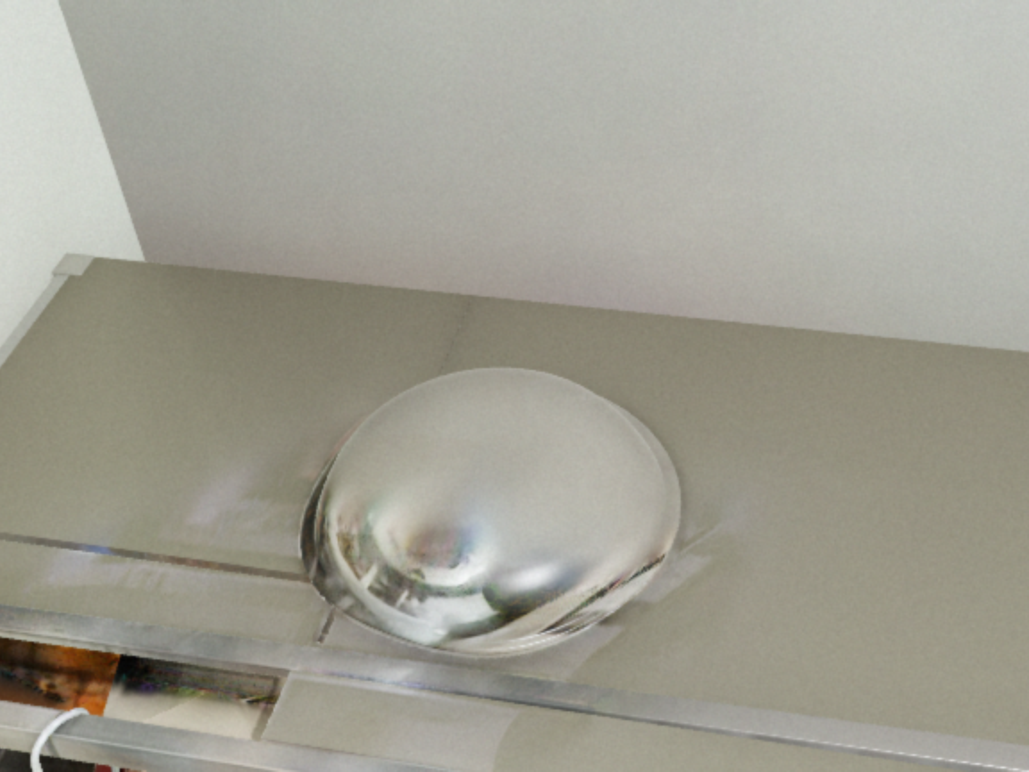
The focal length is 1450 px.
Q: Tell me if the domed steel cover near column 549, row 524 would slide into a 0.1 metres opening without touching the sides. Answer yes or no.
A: no
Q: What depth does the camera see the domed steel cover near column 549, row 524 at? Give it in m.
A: 1.27 metres
